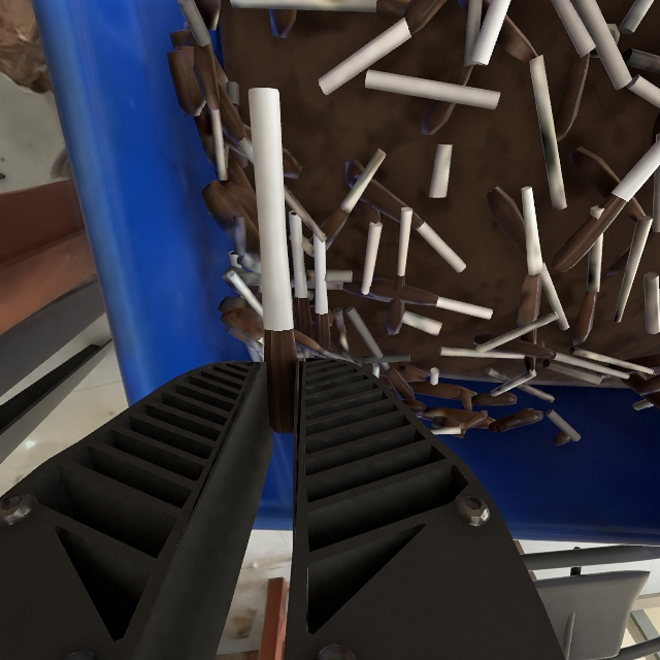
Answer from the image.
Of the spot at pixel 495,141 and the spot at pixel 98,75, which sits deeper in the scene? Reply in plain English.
Comparing the spot at pixel 98,75 and the spot at pixel 495,141, the more distant object is the spot at pixel 495,141.
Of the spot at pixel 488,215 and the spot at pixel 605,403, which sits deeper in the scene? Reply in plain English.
Comparing the spot at pixel 605,403 and the spot at pixel 488,215, the more distant object is the spot at pixel 605,403.
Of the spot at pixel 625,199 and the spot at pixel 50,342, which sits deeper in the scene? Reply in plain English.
Comparing the spot at pixel 50,342 and the spot at pixel 625,199, the more distant object is the spot at pixel 50,342.
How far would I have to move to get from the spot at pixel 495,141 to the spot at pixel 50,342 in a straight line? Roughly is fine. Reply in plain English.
In the real scene, the spot at pixel 495,141 and the spot at pixel 50,342 are separated by 0.66 meters, point to point.
